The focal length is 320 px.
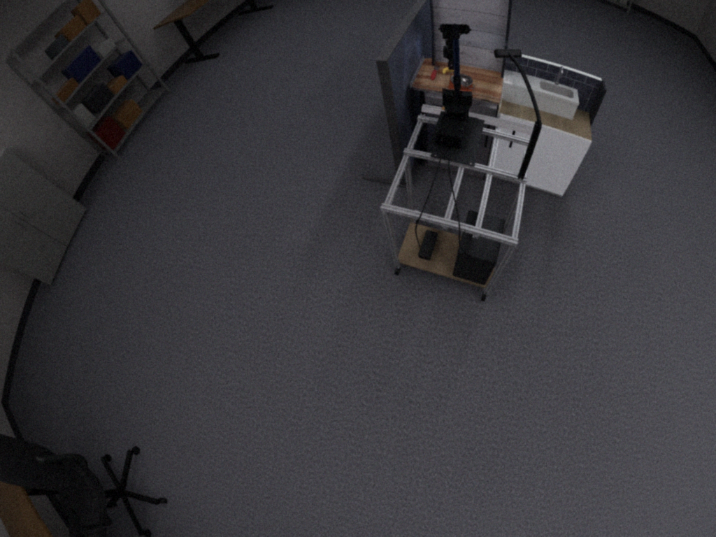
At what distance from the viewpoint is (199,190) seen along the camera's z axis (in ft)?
6.948

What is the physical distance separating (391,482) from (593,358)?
1.127 metres

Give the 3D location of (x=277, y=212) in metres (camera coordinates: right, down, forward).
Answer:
(-0.489, -0.337, 1.876)

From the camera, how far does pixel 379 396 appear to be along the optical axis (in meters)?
1.382

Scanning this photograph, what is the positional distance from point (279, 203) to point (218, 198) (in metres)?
0.506

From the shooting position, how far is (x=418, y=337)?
1.448m

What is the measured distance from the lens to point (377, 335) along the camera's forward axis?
1490 mm

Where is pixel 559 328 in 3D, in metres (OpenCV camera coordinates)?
(0.968, 0.291, 1.312)

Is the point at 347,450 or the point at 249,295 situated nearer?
the point at 347,450

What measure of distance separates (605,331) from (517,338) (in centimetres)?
49.9

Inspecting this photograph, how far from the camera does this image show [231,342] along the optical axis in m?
1.623

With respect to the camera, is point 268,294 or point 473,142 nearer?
point 473,142

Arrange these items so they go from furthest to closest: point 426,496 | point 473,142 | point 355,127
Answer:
point 355,127
point 426,496
point 473,142

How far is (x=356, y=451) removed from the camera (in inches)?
51.27

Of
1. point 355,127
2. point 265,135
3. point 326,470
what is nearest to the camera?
point 326,470

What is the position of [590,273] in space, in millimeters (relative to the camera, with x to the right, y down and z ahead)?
(1214, 27, 1365)

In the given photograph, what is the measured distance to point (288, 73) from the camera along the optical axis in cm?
247.6

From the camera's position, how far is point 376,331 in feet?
4.912

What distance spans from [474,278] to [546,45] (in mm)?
2559

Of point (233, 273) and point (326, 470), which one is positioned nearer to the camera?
point (326, 470)

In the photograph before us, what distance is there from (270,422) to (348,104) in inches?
83.52

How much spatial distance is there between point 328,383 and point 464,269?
81.3 centimetres

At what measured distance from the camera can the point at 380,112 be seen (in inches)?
80.11
